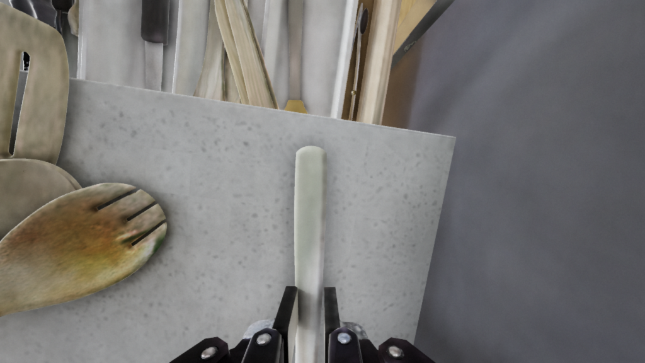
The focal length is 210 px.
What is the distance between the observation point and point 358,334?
0.089m

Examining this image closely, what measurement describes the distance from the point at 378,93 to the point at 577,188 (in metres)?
0.161

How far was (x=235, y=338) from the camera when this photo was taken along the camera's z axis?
0.149m

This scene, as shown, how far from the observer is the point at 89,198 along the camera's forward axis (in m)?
0.121

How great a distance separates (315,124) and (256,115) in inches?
1.50

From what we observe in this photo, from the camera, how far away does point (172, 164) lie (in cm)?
13.4

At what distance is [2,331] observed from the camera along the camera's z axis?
0.459 ft

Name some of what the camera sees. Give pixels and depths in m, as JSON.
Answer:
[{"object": "wooden utensil", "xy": [80, 254], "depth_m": 0.125}, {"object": "wooden utensils", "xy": [235, 64], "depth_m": 0.229}]

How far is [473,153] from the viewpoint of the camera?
124 mm

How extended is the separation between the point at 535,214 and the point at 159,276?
0.212m

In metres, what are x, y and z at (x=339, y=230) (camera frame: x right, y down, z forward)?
(0.012, 0.034, 0.144)

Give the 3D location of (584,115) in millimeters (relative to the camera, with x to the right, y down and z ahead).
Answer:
(95, -24, 75)

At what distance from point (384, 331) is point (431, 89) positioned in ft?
0.653

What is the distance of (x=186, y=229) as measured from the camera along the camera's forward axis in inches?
5.46

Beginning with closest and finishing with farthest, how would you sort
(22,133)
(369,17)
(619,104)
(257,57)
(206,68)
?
(619,104) < (22,133) < (257,57) < (206,68) < (369,17)

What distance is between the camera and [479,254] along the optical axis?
111 millimetres

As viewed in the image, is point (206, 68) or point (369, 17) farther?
point (369, 17)

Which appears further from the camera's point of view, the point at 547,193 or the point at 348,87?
the point at 348,87
